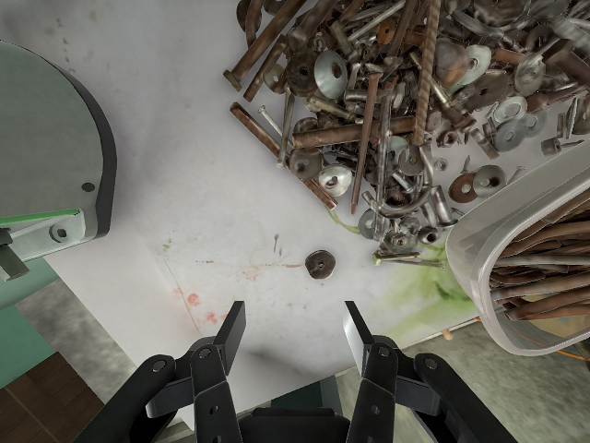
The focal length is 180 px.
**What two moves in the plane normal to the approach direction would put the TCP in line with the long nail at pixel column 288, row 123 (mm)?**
5 left, then 144 up

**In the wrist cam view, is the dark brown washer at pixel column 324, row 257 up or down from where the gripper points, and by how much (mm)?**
16 up

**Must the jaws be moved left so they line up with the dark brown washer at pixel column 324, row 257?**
No

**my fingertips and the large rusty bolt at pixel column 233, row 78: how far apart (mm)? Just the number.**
189

